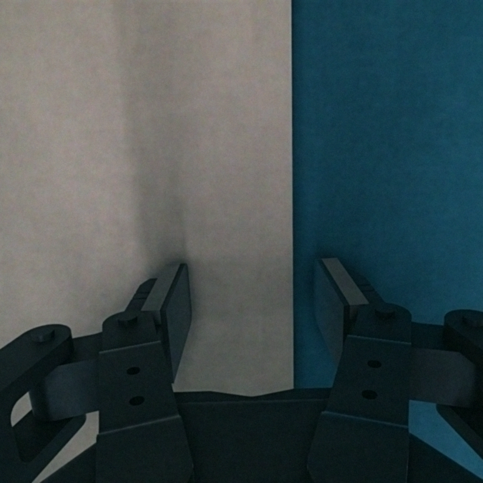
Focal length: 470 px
Query: How much approach distance remains between the fingertips and the spot at pixel (70, 320) (centimeters)?
Result: 0.7 centimetres.
Query: how to center the jaws on the spot at pixel (50, 180)? left or right, up or down, how much
Measure in centimeters.
Result: 6.5 centimetres to the left, then 3.6 centimetres up.
Query: Looking at the image, does the spot at pixel (70, 320) sit to the right of the end effector? Write 1 for yes and 0 for no.
Result: 0
